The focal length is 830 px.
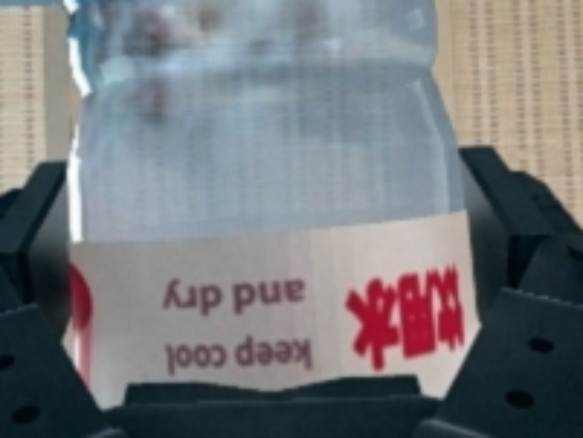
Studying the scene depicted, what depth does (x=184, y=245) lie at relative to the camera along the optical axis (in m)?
0.117

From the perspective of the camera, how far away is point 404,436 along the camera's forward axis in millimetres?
83

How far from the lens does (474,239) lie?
5.46 inches

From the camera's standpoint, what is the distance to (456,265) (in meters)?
0.131

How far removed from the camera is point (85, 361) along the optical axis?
13.1 cm

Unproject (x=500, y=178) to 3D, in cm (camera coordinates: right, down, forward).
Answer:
(3.3, -0.7, 13.6)

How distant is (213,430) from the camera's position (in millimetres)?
84

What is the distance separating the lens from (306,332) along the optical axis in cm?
11.6

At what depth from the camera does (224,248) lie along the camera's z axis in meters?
0.115

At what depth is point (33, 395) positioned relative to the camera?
7.9 centimetres
